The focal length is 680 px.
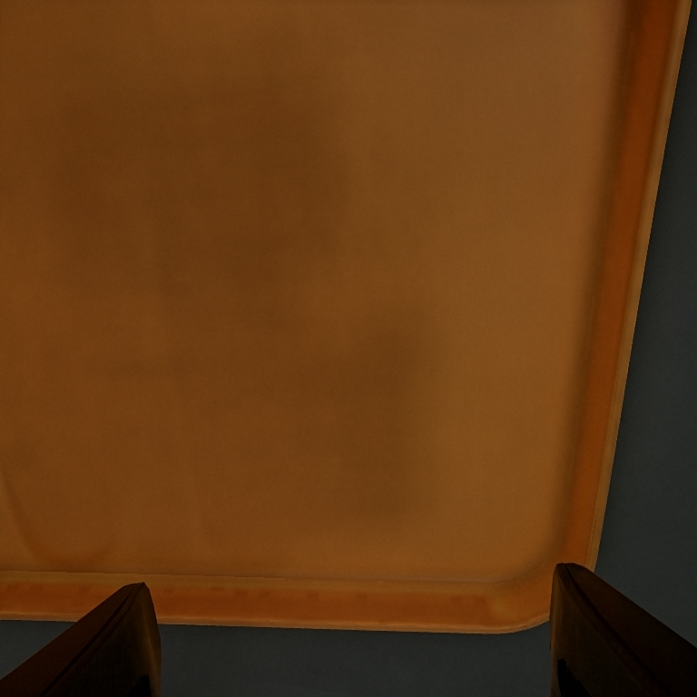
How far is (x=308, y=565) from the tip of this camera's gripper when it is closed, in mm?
140

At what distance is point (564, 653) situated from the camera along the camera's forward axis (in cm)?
8.5

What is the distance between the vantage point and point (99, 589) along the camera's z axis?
0.229 meters

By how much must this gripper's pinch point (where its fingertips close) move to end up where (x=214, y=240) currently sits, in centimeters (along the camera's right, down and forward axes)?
(-3.7, -6.7, 9.3)

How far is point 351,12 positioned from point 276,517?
151 millimetres

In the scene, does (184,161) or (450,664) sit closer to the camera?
(184,161)

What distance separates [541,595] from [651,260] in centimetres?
11.1

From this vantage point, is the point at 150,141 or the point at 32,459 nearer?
the point at 150,141

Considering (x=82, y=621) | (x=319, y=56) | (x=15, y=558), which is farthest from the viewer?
(x=15, y=558)

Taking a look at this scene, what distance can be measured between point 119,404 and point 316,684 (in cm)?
13.3

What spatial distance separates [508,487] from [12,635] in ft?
0.621

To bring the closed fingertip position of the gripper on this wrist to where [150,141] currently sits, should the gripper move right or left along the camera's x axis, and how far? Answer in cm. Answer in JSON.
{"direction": "left", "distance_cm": 5.2}

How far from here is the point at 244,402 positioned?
0.207 m

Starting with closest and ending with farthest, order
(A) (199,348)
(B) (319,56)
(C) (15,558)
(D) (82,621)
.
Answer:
(D) (82,621) < (B) (319,56) < (A) (199,348) < (C) (15,558)

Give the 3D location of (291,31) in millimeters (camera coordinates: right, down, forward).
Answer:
(-14, -78, 168)

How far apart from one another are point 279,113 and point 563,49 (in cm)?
7.2

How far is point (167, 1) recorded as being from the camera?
0.545 ft

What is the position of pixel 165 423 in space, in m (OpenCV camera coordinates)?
(-0.057, 0.023, 0.211)

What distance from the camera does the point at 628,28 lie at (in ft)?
0.540

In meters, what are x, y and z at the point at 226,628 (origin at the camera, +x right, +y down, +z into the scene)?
(-0.044, 0.102, 0.247)

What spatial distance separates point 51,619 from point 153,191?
143 millimetres

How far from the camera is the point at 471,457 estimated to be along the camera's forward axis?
212 millimetres

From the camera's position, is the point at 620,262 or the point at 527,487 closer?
the point at 620,262

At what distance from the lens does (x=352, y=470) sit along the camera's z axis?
0.216 m

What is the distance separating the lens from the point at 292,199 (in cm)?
18.3

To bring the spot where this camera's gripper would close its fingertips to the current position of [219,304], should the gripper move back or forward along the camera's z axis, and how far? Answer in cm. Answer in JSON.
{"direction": "forward", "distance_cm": 10.0}

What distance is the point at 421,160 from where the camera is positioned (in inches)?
7.03
